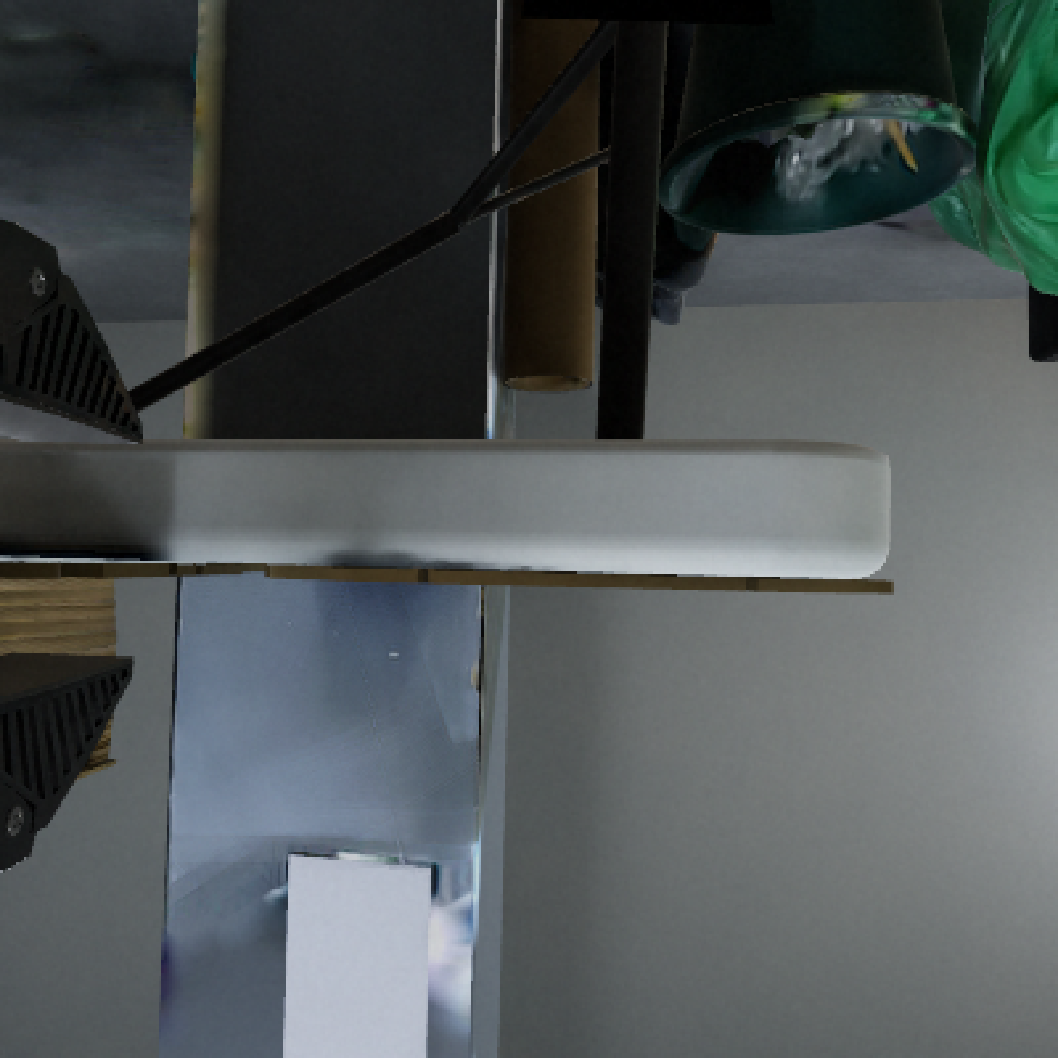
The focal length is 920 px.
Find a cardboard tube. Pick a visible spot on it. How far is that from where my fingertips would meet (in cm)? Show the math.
Where the fingertips would meet: pixel (81, 548), depth ~ 20.4 cm
Cardboard tube: pixel (540, 249), depth ~ 94.9 cm
Forward = object depth - fingertip depth = 94.9 - 20.4 = 74.5 cm
Right of the fingertips ~ 18.9 cm
Down from the fingertips ~ -29.3 cm
Distance = sqrt(forward**2 + right**2 + down**2) = sqrt(74.5**2 + 18.9**2 + (-29.3)**2) = 82.3 cm
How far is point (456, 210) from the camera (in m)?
0.614
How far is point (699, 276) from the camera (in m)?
1.165
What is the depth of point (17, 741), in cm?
15.5
